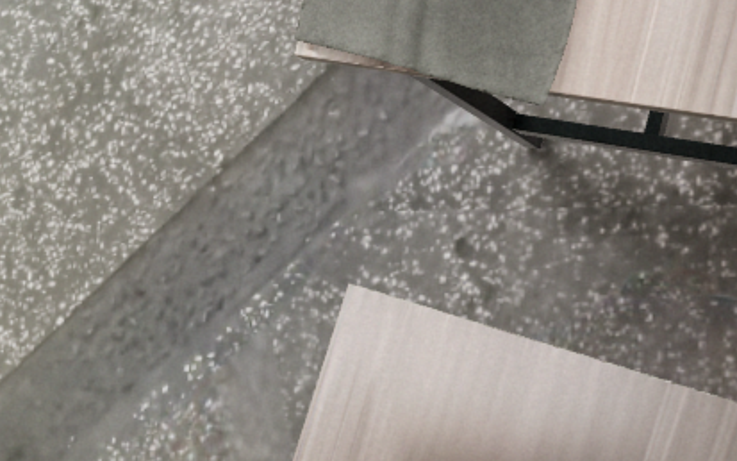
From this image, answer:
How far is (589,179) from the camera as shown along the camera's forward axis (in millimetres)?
1237

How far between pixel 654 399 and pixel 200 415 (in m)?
0.728

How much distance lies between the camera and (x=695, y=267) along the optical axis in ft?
3.877

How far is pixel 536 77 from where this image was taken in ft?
2.604

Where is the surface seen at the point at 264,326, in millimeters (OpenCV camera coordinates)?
(-109, 101, 1364)

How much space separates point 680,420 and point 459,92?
0.404 metres

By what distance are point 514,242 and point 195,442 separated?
40.9cm

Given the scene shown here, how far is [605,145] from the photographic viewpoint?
1152 millimetres

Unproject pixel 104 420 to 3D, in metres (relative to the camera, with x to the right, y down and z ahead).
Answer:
(-0.295, 0.212, 1.437)

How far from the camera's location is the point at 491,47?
0.807m

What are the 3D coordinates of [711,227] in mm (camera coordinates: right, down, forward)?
(308, -2, 1181)

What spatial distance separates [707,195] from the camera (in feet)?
3.893

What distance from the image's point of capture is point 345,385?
2.731 ft

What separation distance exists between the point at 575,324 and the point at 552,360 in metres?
0.452

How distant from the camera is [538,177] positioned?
1259 millimetres

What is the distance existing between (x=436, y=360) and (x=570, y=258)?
17.85 inches

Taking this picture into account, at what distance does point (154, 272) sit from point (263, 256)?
139mm

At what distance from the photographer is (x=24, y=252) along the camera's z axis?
151.7 centimetres
